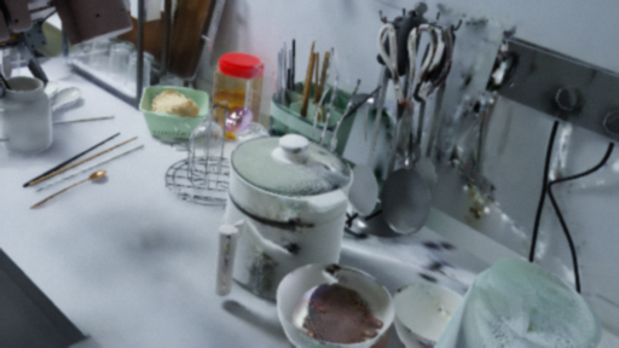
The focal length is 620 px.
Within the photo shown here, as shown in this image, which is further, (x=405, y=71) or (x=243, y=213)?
(x=405, y=71)

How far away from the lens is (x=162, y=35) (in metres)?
1.238

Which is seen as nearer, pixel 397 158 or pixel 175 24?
pixel 397 158

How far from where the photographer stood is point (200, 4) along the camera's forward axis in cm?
121.6

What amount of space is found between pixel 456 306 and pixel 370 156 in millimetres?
268

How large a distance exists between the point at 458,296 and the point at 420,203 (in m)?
0.169

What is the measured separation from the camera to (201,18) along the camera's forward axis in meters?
1.219

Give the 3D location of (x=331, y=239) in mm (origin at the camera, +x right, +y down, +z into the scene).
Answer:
(30, 88, 822)

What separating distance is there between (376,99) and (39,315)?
60.3 centimetres

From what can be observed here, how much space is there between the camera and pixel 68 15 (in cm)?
67.2

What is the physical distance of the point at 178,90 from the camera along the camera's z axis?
124.0cm

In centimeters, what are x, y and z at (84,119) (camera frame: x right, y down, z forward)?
(-43.1, -10.5, 118.3)

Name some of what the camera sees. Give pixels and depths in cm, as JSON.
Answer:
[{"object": "white electric pot", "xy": [241, 237], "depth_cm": 81.5}, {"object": "dark grey utensil", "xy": [409, 215], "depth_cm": 95.2}, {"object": "rack", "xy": [154, 10], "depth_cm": 119.6}, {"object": "glass lid", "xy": [300, 174], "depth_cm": 78.8}]

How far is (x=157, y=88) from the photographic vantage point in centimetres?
123.3

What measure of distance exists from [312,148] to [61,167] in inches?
17.92

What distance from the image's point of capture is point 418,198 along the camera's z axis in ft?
3.075

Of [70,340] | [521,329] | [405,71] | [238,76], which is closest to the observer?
[521,329]

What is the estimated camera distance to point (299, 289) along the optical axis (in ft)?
2.648
